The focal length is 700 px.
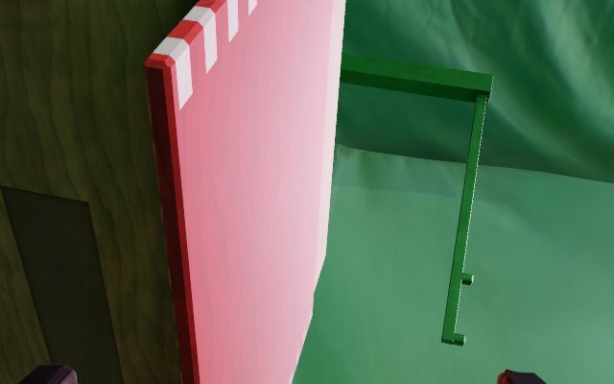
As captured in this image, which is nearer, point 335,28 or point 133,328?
point 133,328

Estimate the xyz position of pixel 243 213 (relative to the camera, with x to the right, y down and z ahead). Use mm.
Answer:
(-13, 5, 145)

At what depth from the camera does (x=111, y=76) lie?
13.2 centimetres

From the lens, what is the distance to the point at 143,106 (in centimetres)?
13.5

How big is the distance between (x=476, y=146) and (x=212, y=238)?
12.64 inches

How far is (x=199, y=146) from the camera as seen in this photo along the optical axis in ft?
0.359

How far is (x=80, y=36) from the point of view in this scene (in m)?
0.129

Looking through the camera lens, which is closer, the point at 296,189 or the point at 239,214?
the point at 239,214

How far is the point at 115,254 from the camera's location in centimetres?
16.3

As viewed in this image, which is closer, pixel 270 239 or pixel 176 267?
pixel 176 267

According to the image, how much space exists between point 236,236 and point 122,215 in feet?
0.096

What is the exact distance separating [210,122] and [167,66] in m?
0.022

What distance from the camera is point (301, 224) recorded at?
0.223 metres

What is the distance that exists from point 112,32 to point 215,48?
2.8cm

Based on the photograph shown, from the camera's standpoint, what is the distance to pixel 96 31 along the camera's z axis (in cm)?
12.7

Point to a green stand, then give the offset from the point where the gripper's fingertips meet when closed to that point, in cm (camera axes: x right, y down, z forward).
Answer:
(370,76), offset (4.5, -11.4, 32.2)

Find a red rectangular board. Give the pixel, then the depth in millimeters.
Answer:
[221, 123], 119 millimeters

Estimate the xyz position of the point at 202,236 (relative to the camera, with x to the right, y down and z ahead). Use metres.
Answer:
(-0.018, 0.008, 0.120)

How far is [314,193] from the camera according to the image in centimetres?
23.8
